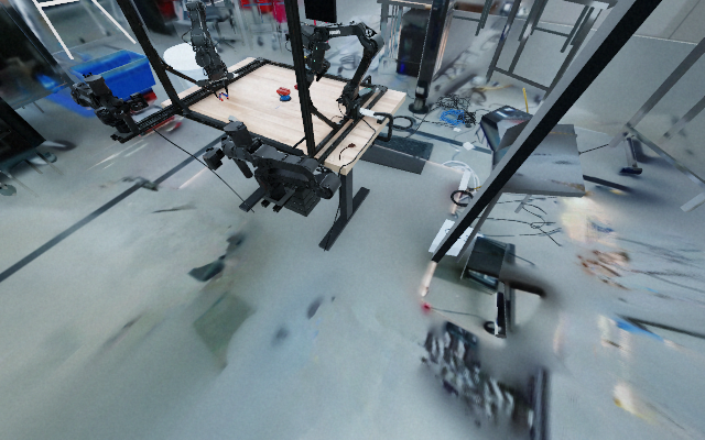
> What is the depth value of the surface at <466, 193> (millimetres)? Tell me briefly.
2228 mm, roughly.
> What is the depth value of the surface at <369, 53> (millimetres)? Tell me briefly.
1081 mm, roughly.
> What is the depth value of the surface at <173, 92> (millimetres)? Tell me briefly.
1354 mm, roughly.
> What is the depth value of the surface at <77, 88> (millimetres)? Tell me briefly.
1191 mm, roughly.
